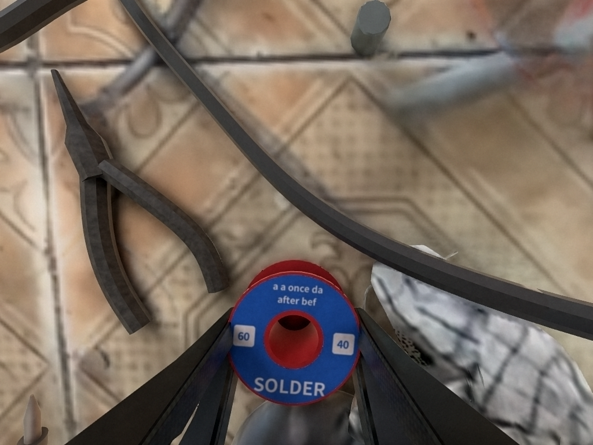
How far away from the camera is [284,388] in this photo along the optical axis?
8.2 centimetres

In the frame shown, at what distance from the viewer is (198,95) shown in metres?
0.083

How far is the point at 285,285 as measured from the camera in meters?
0.081

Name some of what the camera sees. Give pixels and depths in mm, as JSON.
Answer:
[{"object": "dark grey cord", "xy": [423, 269], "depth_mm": 51}]

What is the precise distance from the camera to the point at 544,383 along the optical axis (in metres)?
0.082

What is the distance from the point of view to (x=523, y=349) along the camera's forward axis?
0.269 ft

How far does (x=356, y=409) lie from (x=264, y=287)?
6.7 centimetres

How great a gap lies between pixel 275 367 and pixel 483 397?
0.262ft

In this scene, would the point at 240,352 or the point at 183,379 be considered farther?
the point at 240,352

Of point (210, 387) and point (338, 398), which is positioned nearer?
point (210, 387)

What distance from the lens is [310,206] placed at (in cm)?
6.5

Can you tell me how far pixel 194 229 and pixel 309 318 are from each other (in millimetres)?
63

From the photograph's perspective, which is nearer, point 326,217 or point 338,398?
point 326,217

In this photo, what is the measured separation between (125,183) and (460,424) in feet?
0.432

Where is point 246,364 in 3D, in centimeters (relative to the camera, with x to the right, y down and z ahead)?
(-1.9, 5.4, 8.2)

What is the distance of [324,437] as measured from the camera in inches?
3.40

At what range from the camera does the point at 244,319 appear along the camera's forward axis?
0.267 ft

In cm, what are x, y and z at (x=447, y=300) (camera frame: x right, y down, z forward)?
(5.7, 2.9, 8.0)
